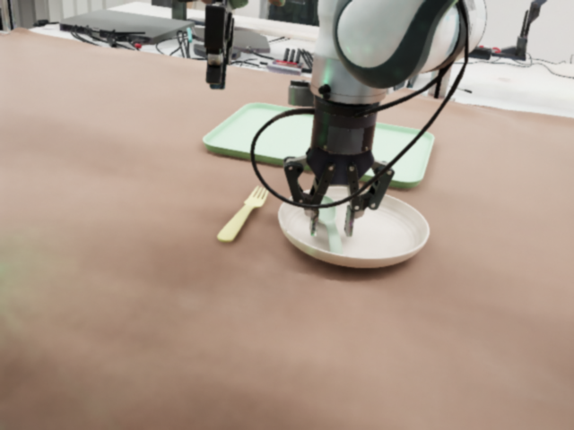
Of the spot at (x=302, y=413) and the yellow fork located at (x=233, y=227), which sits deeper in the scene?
The yellow fork located at (x=233, y=227).
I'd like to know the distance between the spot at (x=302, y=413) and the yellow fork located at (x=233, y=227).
Just about 32.9cm.
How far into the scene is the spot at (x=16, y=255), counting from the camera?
The depth is 74.7cm.
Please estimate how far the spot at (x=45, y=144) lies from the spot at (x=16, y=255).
Approximately 35.7cm.
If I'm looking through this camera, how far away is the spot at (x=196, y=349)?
Looks like 62.3cm.
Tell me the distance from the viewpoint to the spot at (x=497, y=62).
The depth is 193.2cm.
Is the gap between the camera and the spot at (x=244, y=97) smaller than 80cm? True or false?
False
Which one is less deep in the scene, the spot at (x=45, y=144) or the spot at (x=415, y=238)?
Going with the spot at (x=415, y=238).
